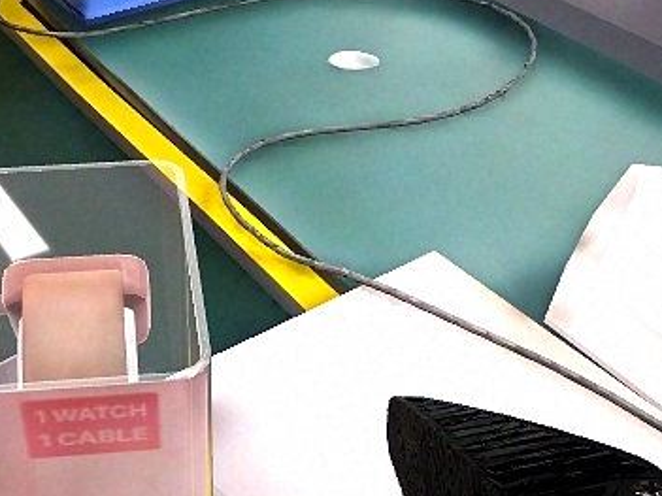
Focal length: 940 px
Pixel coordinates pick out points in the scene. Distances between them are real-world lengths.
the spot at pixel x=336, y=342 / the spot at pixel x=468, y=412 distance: 375 mm.
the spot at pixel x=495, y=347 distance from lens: 545 mm.
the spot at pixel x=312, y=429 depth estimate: 486 mm.
